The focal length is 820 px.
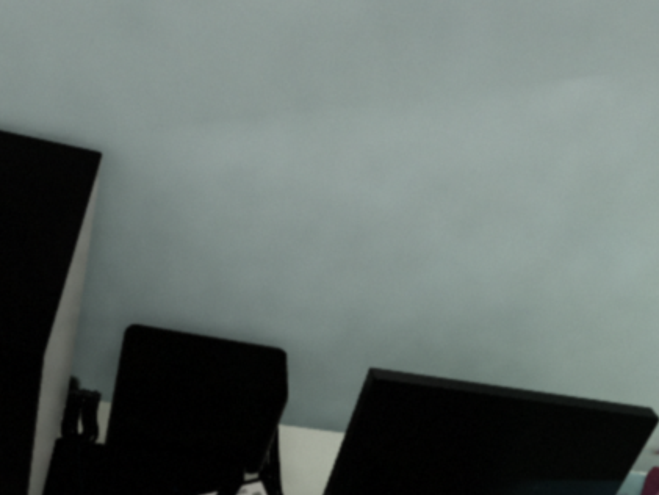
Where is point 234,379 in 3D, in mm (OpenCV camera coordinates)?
(-113, 157, 962)

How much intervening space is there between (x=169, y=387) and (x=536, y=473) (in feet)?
1.381

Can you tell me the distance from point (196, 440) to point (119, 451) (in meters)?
0.093

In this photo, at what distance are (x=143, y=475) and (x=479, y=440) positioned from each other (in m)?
0.403

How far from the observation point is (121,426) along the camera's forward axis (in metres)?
0.971

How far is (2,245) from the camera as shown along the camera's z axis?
697mm

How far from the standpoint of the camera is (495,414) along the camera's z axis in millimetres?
837

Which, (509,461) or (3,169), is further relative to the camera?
(509,461)

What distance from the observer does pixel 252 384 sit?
0.965m

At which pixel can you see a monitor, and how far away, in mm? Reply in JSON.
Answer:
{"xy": [511, 455], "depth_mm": 867}

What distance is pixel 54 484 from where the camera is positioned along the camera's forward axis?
36.07 inches

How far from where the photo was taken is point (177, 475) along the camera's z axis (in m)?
0.978

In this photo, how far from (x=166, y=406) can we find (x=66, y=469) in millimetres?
136

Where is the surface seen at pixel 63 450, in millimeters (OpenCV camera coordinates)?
(-317, 241, 957)

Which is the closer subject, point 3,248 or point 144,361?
point 3,248

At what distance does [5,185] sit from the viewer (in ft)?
2.511

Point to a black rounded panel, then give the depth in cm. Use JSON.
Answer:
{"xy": [227, 401], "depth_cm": 95.5}

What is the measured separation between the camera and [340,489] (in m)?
0.848
